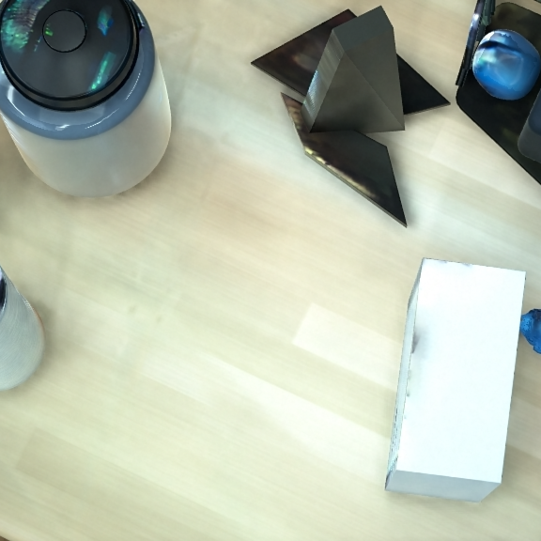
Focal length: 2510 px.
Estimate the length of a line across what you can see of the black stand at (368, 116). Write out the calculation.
Actual size: about 8.3 cm
Edge pixels: (310, 158), (423, 78)
Size in pixels = sqrt((423 - 310)^2 + (158 - 78)^2) = 138 px
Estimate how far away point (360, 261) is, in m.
1.479
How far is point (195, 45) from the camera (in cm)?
149.7
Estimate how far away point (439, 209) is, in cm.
148.5
